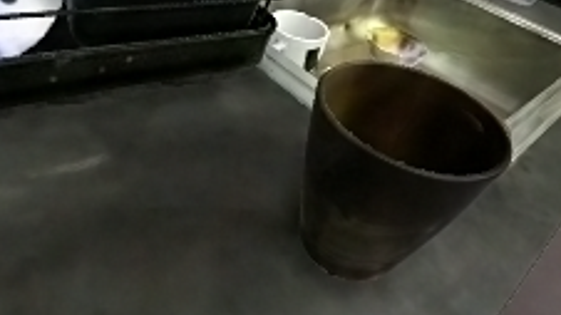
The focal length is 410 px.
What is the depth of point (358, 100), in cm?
24.8
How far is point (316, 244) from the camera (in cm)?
23.5
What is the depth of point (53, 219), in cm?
23.8
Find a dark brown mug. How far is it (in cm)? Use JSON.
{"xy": [383, 172], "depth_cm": 17.2}
